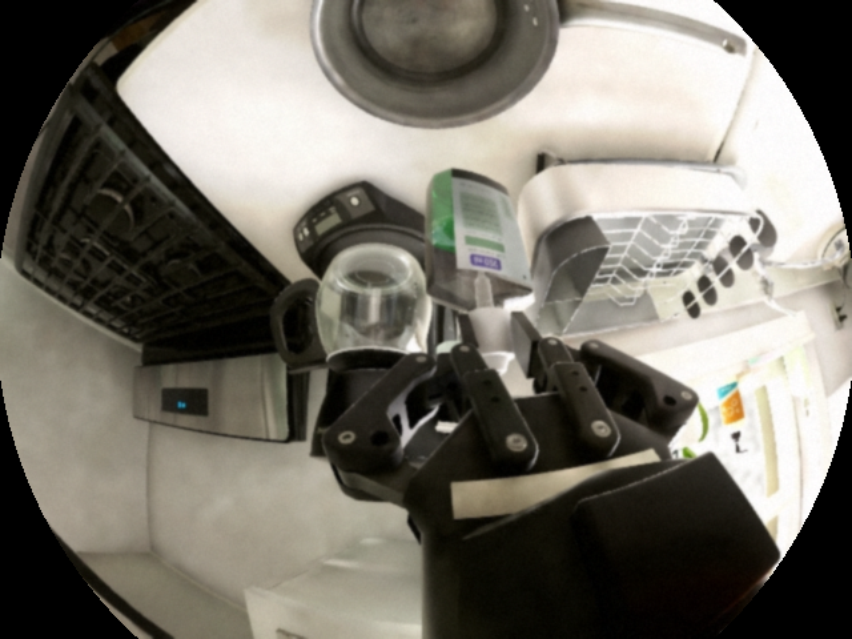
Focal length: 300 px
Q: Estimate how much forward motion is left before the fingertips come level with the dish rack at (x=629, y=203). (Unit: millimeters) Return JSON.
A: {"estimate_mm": 83}
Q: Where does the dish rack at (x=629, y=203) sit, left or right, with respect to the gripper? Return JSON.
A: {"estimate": "right"}
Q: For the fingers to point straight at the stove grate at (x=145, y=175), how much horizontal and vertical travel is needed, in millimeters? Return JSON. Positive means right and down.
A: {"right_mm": -368, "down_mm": -145}
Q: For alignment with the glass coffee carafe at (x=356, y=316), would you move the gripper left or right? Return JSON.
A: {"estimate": "left"}
